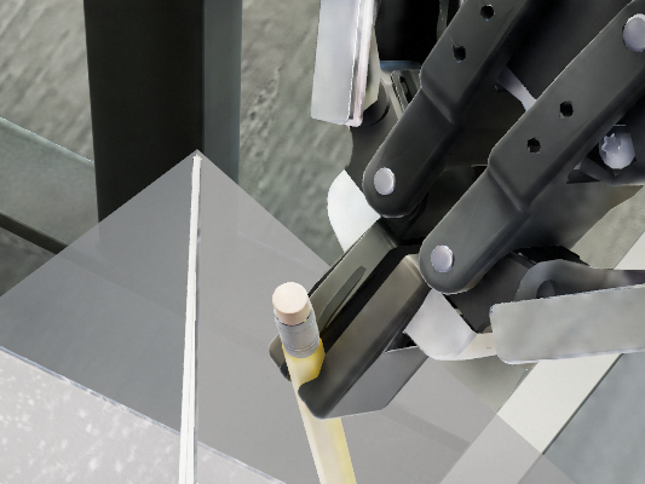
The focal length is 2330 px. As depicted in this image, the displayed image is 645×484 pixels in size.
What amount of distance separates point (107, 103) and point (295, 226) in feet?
1.012

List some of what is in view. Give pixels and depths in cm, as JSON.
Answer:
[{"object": "yellow pencil", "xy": [338, 466], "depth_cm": 47.0}]

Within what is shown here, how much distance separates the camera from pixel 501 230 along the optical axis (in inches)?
15.69

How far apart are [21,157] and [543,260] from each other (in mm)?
1238

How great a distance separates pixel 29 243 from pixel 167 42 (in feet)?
1.249

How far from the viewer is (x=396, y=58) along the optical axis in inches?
17.10

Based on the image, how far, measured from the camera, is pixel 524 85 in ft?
1.308

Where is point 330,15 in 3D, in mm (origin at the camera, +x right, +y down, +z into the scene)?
(2, -41, 419)

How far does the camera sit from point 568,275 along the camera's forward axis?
1.294 feet

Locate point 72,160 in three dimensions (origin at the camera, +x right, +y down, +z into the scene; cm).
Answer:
(-17.4, -5.7, 161.7)

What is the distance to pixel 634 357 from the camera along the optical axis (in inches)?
28.45

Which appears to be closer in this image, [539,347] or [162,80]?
[539,347]

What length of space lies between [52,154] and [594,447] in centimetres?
91.7

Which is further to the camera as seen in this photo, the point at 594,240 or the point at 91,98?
the point at 594,240

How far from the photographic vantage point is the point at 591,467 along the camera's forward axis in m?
0.770

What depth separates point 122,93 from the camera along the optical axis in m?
1.416

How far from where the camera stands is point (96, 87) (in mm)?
1426

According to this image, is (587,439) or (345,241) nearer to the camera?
(345,241)
